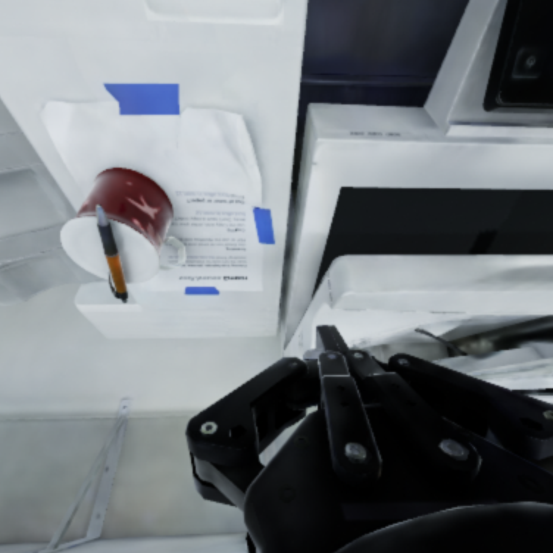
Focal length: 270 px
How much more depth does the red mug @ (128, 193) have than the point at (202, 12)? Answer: The red mug @ (128, 193) is 0.051 m farther back.
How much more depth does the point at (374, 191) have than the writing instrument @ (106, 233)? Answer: The point at (374, 191) is 0.088 m farther back.
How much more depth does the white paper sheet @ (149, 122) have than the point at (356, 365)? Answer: The white paper sheet @ (149, 122) is 0.175 m farther back.
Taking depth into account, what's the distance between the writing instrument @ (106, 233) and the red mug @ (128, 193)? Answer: Approximately 0.062 m.
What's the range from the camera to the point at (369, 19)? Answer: 0.374 m or so.
